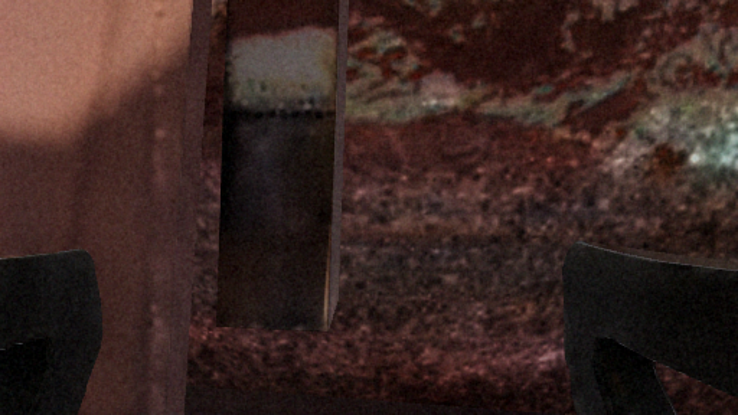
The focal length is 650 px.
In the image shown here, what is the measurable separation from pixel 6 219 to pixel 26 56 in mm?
34

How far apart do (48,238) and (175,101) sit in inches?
1.55

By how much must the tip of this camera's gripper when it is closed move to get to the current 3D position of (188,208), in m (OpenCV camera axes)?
(-0.034, -0.011, 0.052)

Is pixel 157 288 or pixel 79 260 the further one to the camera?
pixel 157 288

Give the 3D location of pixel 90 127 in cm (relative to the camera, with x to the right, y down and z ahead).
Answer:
(-5.8, -1.7, 13.6)

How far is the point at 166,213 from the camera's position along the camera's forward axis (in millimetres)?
137

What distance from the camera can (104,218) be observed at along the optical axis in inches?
5.39

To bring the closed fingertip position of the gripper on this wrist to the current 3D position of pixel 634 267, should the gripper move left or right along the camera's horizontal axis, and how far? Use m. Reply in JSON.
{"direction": "right", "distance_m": 0.032}

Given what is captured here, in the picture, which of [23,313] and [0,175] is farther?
[0,175]

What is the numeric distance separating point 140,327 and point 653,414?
10.3 centimetres

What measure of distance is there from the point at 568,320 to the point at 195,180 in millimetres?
89

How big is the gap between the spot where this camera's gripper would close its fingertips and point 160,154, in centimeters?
6.4

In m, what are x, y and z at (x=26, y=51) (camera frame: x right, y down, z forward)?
(-0.071, -0.032, 0.135)

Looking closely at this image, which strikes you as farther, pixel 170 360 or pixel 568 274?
pixel 170 360

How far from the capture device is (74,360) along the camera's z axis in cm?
8.2

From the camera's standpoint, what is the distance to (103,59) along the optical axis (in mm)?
135

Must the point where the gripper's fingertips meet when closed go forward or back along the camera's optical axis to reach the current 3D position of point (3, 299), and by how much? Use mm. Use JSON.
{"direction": "back", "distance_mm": 23}

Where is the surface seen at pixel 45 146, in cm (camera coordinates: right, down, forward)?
(-6.7, -1.3, 13.6)

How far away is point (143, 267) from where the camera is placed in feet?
0.451

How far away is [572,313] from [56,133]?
0.109 metres

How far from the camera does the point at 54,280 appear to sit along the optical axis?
0.077 m

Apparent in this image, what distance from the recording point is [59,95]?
0.446ft

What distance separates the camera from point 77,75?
0.136 meters

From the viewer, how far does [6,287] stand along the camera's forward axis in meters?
0.067

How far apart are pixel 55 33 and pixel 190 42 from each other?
28mm
